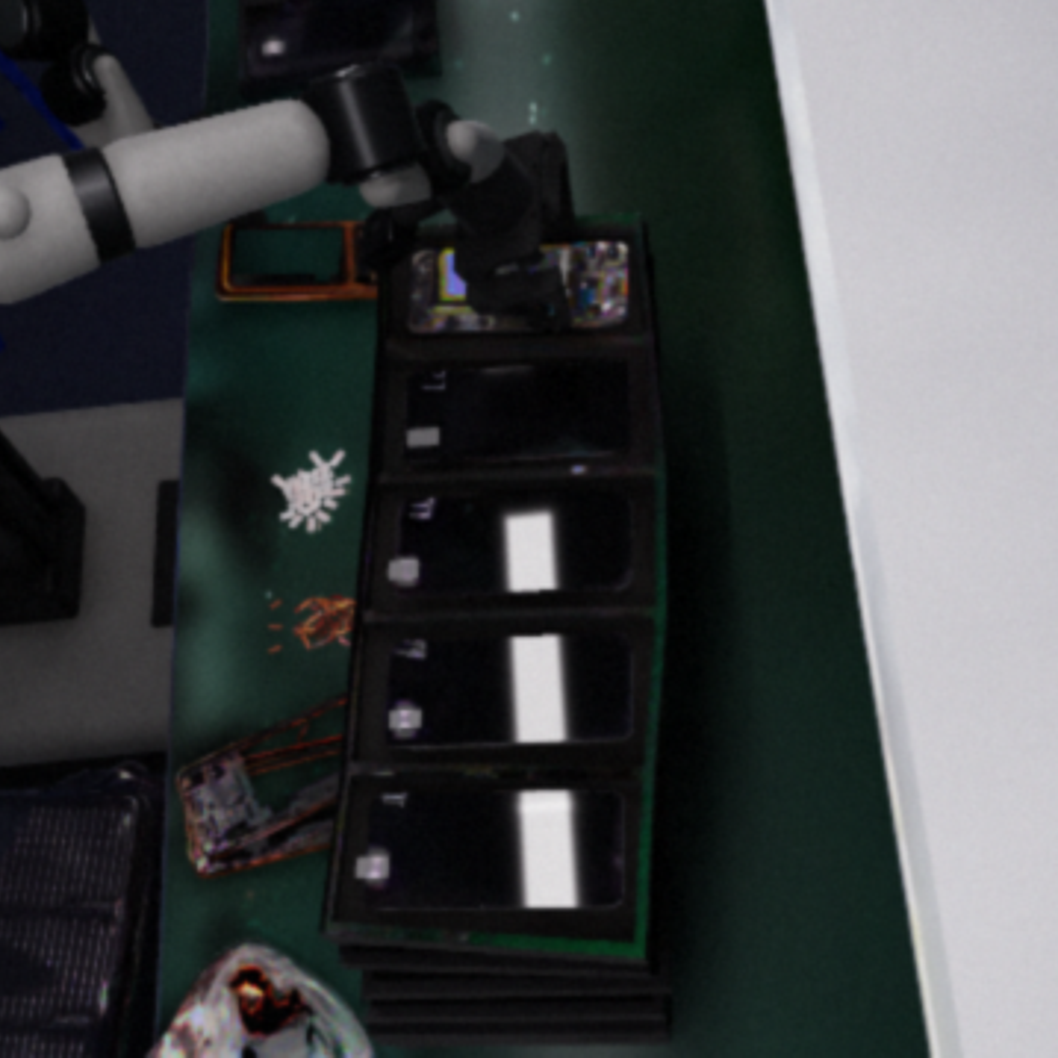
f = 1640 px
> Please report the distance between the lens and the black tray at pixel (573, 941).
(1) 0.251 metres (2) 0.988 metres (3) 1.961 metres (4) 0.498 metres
(2) 0.988 metres
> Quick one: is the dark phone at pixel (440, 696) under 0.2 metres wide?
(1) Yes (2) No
(1) Yes
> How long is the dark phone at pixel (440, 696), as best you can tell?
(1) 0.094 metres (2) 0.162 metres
(2) 0.162 metres
